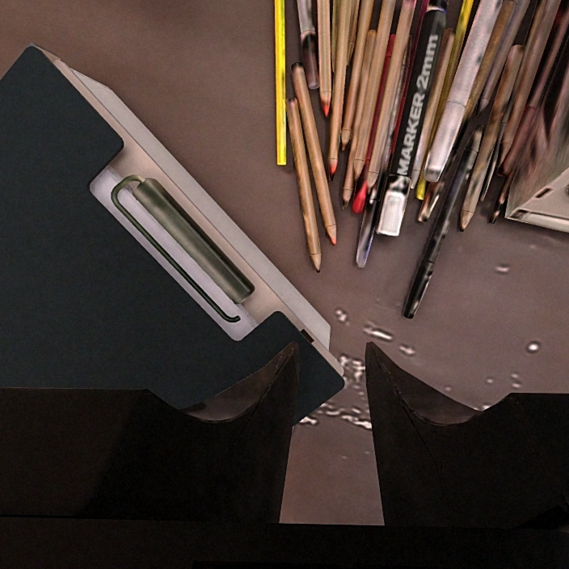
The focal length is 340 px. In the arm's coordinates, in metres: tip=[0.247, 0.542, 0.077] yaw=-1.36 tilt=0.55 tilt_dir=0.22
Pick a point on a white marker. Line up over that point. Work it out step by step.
White marker: pixel (447, 132)
Where the gripper would land: (335, 276)
Error right in the image ≈ 0.075 m
Error up in the image ≈ 0.101 m
Image right, in the arm's axes = (cos(yaw), sin(yaw)) = (cos(-1.36), sin(-1.36)) = (0.209, -0.978)
Image up, in the arm's axes = (-sin(yaw), cos(yaw)) = (0.978, 0.209)
Move = error right * image right + error up * image up = 0.075 * (0.209, -0.978) + 0.101 * (0.978, 0.209) = (0.114, -0.052) m
New position = tip + move = (0.247, 0.542) + (0.114, -0.052) = (0.361, 0.490) m
Length of the move = sqrt(0.114^2 + (-0.052)^2) = 0.125 m
Lined up already (within 0.02 m)? 0.125 >= 0.02, so no
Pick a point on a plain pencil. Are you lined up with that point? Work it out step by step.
Plain pencil: pixel (371, 99)
Where the gripper would land: (335, 276)
Error right in the image ≈ 0.024 m
Error up in the image ≈ 0.123 m
Image right, in the arm's axes = (cos(yaw), sin(yaw)) = (cos(-1.36), sin(-1.36)) = (0.209, -0.978)
Image up, in the arm's axes = (-sin(yaw), cos(yaw)) = (0.978, 0.209)
Move = error right * image right + error up * image up = 0.024 * (0.209, -0.978) + 0.123 * (0.978, 0.209) = (0.125, 0.002) m
New position = tip + move = (0.247, 0.542) + (0.125, 0.002) = (0.372, 0.544) m
Length of the move = sqrt(0.125^2 + 0.002^2) = 0.125 m
Lined up (within 0.02 m)? 0.125 >= 0.02, so no
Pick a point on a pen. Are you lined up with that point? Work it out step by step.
Pen: pixel (425, 264)
Where the gripper would land: (335, 276)
Error right in the image ≈ 0.068 m
Error up in the image ≈ 0.011 m
Image right, in the arm's axes = (cos(yaw), sin(yaw)) = (cos(-1.36), sin(-1.36)) = (0.209, -0.978)
Image up, in the arm's axes = (-sin(yaw), cos(yaw)) = (0.978, 0.209)
Move = error right * image right + error up * image up = 0.068 * (0.209, -0.978) + 0.011 * (0.978, 0.209) = (0.025, -0.064) m
New position = tip + move = (0.247, 0.542) + (0.025, -0.064) = (0.272, 0.478) m
Length of the move = sqrt(0.025^2 + (-0.064)^2) = 0.069 m
Lined up (within 0.02 m)? 0.069 >= 0.02, so no
